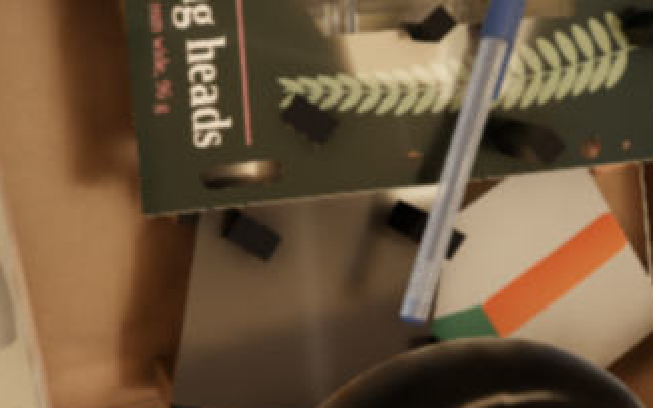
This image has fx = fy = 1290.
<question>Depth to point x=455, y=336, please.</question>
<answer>Approx. 528 mm.</answer>
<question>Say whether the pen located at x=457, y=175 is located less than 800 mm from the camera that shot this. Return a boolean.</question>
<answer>True</answer>
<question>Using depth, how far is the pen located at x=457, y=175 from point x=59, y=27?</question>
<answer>Approx. 164 mm.</answer>
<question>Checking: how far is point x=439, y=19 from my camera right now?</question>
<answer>Approx. 450 mm.</answer>
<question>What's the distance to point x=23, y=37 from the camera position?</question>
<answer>Approx. 492 mm.</answer>
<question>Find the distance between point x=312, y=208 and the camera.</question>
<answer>Approx. 494 mm.</answer>
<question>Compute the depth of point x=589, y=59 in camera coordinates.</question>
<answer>Approx. 493 mm.</answer>
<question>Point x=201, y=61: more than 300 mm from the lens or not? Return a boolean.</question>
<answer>True</answer>
